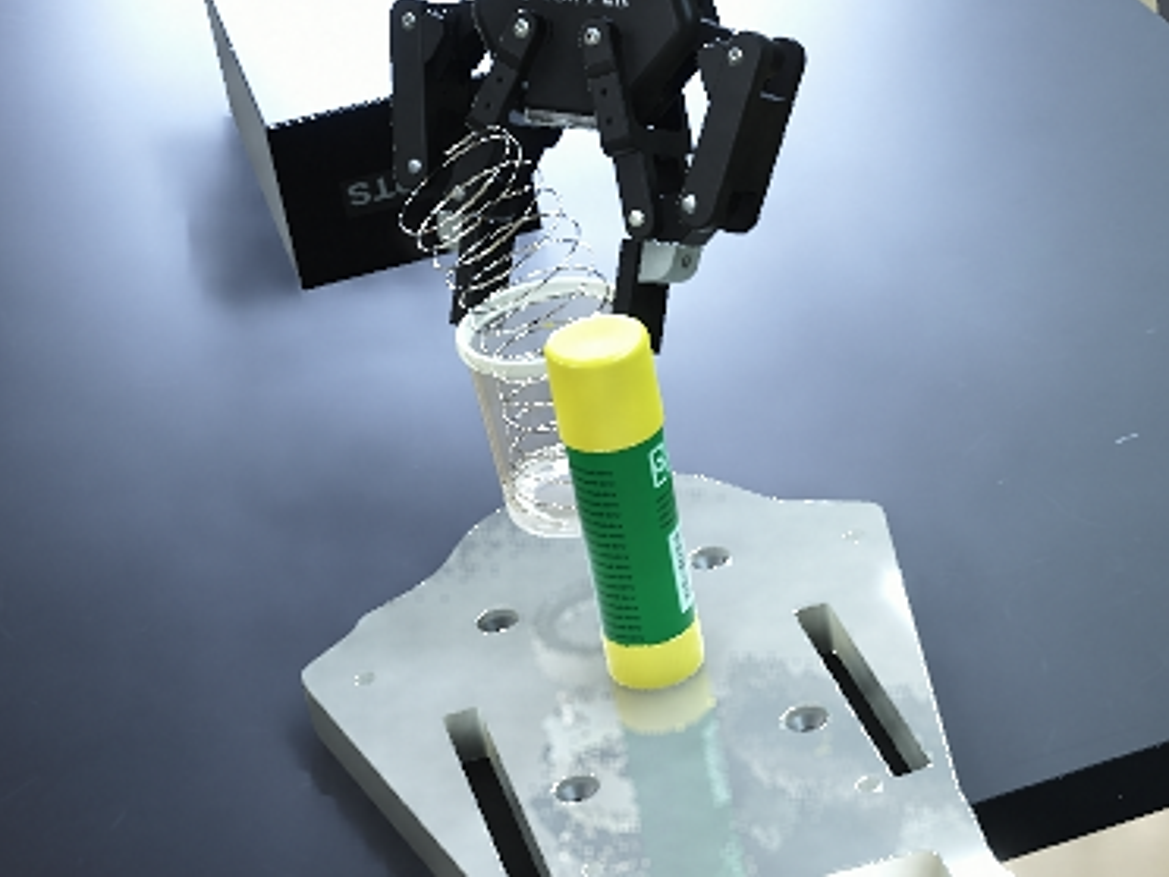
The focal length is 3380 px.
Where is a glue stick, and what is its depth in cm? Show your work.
Location: (630, 598)
Opposite edges: (591, 570), (684, 552)
Apparent size = √((684 − 591)² + (570 − 552)²) = 95 px
True size ≈ 2.8 cm
Depth = focal length × true size ÷ apparent size = 3380 × 2.8 ÷ 95 = 99.6 cm
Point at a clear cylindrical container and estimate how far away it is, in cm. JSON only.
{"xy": [516, 319], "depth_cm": 107.8}
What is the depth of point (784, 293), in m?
1.281
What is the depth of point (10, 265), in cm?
139.9
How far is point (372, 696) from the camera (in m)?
1.040
